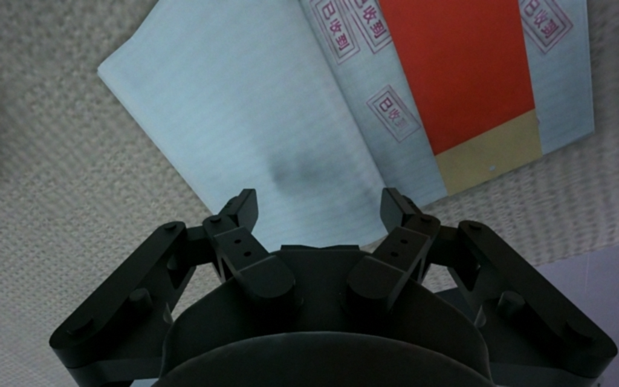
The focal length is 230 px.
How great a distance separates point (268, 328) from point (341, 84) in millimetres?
149

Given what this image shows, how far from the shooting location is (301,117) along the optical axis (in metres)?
0.150

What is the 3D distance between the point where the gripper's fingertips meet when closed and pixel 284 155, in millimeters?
40

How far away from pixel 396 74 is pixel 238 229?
0.461 feet

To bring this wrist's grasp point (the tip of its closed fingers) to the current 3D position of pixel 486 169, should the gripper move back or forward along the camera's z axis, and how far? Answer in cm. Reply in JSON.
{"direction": "forward", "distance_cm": 2.1}

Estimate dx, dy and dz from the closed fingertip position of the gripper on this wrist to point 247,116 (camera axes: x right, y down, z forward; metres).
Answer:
(-0.048, -0.056, 0.000)

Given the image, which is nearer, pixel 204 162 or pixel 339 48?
pixel 339 48

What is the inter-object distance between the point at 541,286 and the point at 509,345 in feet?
0.072

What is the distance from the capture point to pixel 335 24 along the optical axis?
0.472 ft

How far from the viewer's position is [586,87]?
0.152 m

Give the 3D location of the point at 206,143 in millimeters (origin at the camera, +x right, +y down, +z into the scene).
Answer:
(-79, -39, 180)

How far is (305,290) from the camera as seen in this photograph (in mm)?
71

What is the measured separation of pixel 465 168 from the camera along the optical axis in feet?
0.587

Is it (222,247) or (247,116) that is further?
(247,116)

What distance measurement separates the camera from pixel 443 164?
178 mm

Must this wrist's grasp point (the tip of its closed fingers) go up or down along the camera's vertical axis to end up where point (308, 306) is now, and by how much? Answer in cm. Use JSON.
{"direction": "down", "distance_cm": 2.8}

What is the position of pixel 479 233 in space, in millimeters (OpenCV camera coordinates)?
(70, 16, 96)

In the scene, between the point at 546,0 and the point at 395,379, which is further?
the point at 546,0

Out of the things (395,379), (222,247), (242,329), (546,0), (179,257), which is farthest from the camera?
(546,0)

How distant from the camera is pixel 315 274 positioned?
77 millimetres

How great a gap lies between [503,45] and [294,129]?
138 mm

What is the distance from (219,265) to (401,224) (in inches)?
3.38

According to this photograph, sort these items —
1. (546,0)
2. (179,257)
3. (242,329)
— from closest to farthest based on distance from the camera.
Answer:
1. (242,329)
2. (179,257)
3. (546,0)

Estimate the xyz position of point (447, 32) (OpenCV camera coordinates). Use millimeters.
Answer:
(84, -98, 142)

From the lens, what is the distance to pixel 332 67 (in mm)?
154

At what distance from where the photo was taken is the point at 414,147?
17.4 cm
